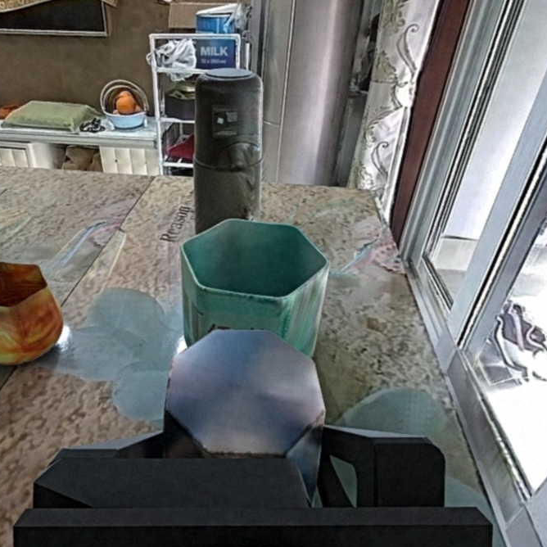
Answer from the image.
Question: How far must the arm move sideways so the gripper is aligned with the orange cup seen at 8,331 (cm)?
Answer: 16.6 centimeters to the left

Question: In the picture from the camera on the wrist, what's the up/down difference between the orange cup seen at 8,331 and the gripper's direction line (cm)?
Answer: 2.5 centimeters up

